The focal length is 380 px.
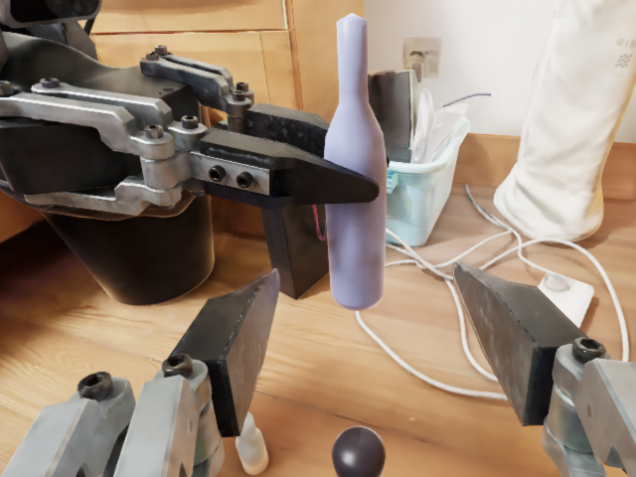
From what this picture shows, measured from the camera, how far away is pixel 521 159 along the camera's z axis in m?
0.701

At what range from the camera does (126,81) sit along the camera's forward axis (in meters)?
0.163

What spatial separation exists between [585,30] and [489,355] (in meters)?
0.641

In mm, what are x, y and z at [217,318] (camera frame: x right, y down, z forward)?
(-24, 19, 94)

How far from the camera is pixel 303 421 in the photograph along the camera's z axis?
45.8 cm

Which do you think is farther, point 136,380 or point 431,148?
point 431,148

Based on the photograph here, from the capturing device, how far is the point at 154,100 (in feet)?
0.424

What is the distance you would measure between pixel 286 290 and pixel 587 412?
0.593 m

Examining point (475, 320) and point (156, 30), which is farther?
point (156, 30)

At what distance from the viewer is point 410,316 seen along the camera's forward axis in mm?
584

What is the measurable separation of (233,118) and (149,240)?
0.467 meters

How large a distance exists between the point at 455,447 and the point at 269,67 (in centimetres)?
56.8

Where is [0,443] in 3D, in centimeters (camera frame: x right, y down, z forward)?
(-37.0, 24.1, 47.5)

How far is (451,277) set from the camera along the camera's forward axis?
0.631 meters

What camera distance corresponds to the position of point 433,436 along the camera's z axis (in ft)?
1.397

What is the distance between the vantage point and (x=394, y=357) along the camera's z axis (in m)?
0.500

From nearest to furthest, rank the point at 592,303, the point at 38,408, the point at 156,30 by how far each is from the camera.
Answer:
1. the point at 38,408
2. the point at 592,303
3. the point at 156,30
